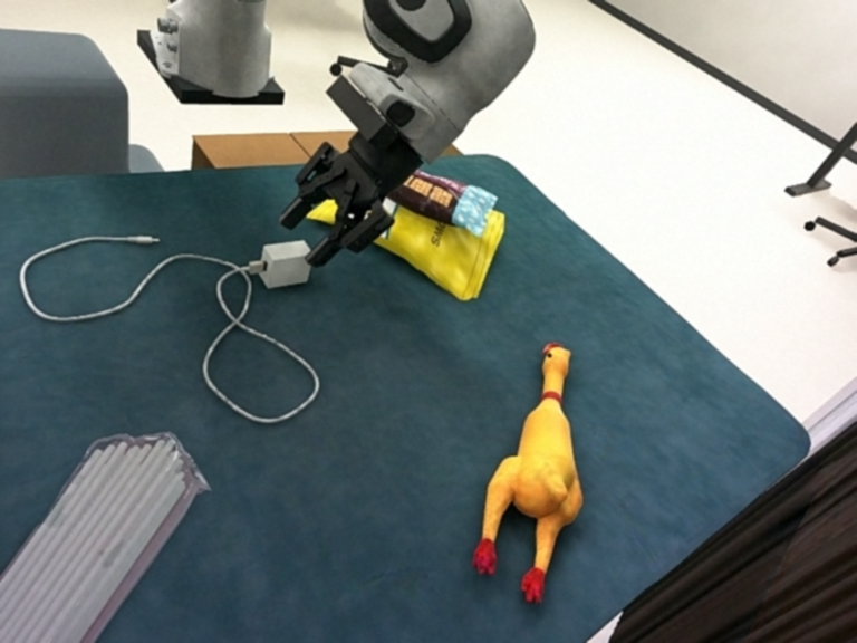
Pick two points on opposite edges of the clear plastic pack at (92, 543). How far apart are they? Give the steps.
Actual size ≈ 8.0 cm
Edges: (49, 509), (139, 579)
Size in pixels = √((139 - 49)² + (579 - 509)²) = 114 px
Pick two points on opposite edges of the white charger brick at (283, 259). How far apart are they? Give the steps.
Actual size ≈ 4.8 cm
Edges: (282, 243), (287, 284)
Size in pixels = √((287 - 282)² + (284 - 243)²) = 41 px
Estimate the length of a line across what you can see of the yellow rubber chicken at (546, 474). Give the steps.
Actual size ≈ 7.4 cm
Edges: (507, 458), (580, 488)
Size in pixels = √((580 - 507)² + (488 - 458)²) = 79 px
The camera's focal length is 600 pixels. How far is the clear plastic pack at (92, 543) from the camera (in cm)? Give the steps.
Distance = focal length · actual size / size in pixels = 600 · 8.0 / 114 = 42.1 cm
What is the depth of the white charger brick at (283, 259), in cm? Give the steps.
Distance = focal length · actual size / size in pixels = 600 · 4.8 / 41 = 70.2 cm
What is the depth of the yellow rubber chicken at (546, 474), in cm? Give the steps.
Distance = focal length · actual size / size in pixels = 600 · 7.4 / 79 = 56.2 cm
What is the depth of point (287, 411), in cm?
57.4
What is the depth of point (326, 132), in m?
1.426
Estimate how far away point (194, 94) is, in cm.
92.2
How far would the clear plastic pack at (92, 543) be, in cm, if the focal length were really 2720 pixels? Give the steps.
Distance = focal length · actual size / size in pixels = 2720 · 8.0 / 114 = 190.9 cm
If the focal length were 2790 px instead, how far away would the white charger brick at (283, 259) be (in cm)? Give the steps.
Distance = focal length · actual size / size in pixels = 2790 · 4.8 / 41 = 326.6 cm
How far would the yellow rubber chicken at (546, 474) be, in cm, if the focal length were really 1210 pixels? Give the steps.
Distance = focal length · actual size / size in pixels = 1210 · 7.4 / 79 = 113.3 cm
